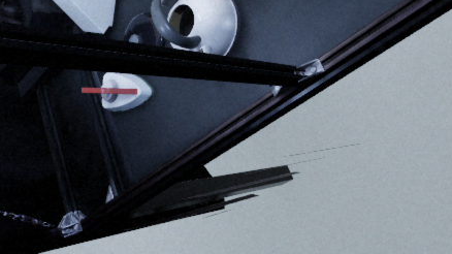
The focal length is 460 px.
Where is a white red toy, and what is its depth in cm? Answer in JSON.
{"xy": [119, 98], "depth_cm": 83.8}
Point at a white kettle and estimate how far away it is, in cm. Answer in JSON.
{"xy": [196, 22], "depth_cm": 66.2}
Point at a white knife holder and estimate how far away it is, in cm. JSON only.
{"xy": [81, 4], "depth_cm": 84.5}
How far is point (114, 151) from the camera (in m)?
0.874
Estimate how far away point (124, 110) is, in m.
0.866
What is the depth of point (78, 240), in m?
0.941
